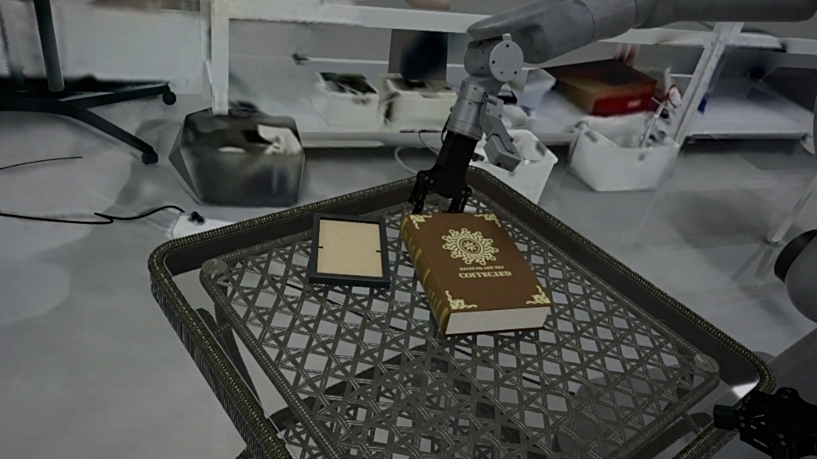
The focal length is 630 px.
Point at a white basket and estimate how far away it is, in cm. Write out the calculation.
Pixel: (611, 156)
Opposite edges: (617, 118), (651, 189)
Apparent span = √((651 − 617)² + (189 − 118)²) = 79 px
Actual span ≈ 34.6 cm
Distance from the camera = focal length × actual span ÷ apparent span = 630 × 34.6 ÷ 79 = 275.9 cm
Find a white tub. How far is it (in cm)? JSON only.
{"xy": [337, 105], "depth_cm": 223.6}
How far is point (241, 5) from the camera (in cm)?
200.7
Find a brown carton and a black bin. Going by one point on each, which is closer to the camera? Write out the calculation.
Brown carton: at (574, 103), depth ≈ 260.7 cm
Black bin: at (238, 154), depth ≈ 200.2 cm
Comparison: 200.2 < 260.7
Answer: black bin
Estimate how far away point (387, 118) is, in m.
2.404
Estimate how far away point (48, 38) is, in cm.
208.3
